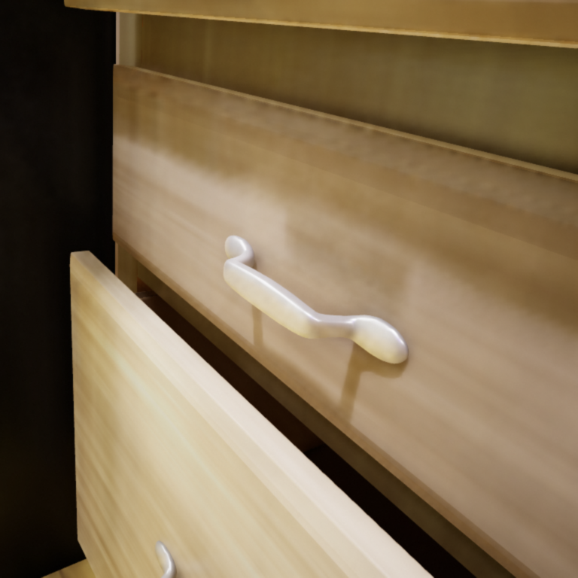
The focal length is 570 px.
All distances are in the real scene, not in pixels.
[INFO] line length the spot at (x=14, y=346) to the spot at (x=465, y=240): 43 cm
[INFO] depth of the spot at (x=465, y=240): 19 cm
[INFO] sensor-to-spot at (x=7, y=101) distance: 42 cm
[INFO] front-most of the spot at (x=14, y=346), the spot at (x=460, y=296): the spot at (x=460, y=296)
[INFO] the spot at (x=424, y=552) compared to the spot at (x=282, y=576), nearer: the spot at (x=282, y=576)
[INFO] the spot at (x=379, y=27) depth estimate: 16 cm
